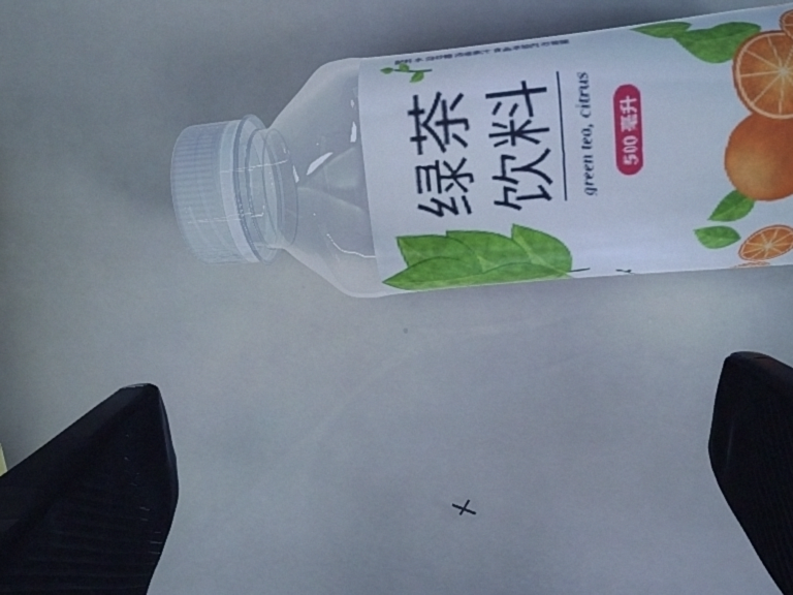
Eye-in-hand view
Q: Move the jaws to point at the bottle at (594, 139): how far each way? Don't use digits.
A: right: thirty-eight millimetres and up: thirty-four millimetres
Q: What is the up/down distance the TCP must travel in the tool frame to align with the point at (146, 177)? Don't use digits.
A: up: five millimetres
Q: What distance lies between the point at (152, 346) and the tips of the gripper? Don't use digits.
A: one hundred fifty-three millimetres
